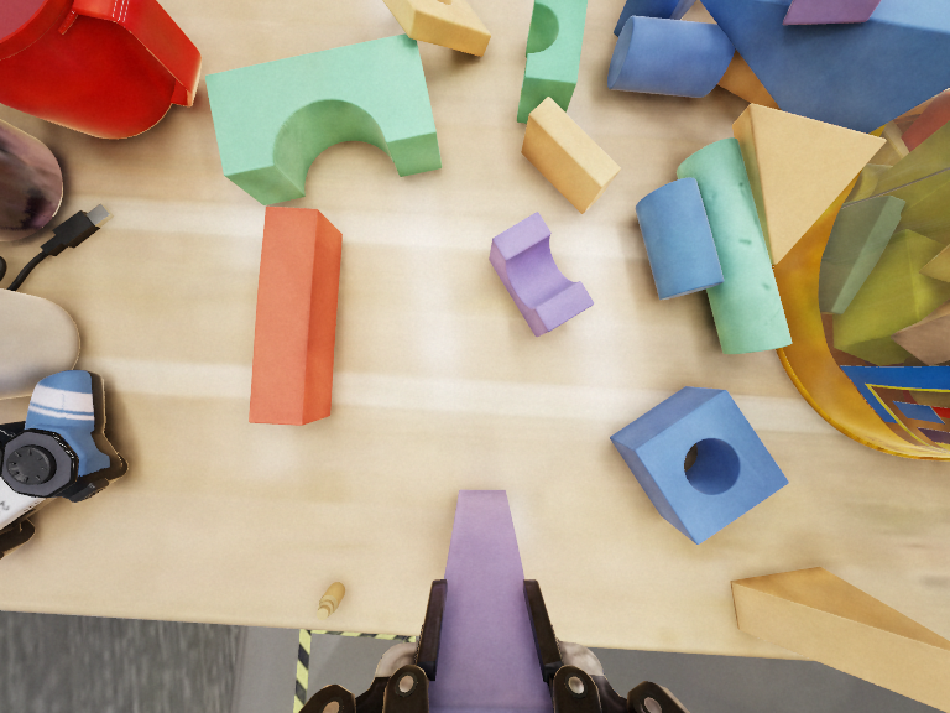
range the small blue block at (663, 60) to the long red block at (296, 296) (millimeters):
312
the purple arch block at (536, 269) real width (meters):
0.041
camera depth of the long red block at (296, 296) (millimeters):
196
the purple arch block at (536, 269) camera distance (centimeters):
21.5
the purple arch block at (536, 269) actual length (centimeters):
7.5
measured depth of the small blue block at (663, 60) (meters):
0.209
